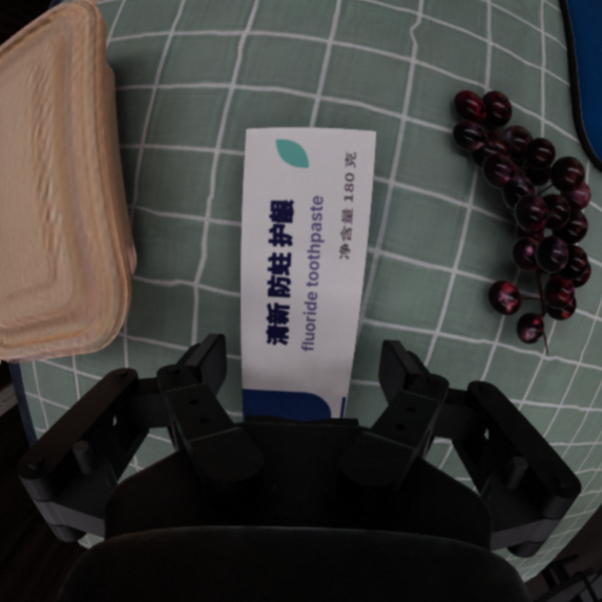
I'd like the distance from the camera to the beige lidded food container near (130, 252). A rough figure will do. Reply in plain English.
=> The beige lidded food container near (130, 252) sits about 16 cm away.
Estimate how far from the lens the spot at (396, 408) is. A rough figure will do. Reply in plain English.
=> Close to 8 cm.
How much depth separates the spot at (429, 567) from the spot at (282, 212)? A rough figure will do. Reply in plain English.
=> I'd say 11 cm.
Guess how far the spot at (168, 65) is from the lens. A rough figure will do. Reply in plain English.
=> I'd estimate 14 cm.
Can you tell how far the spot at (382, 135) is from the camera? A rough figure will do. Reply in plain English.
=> That's 15 cm.
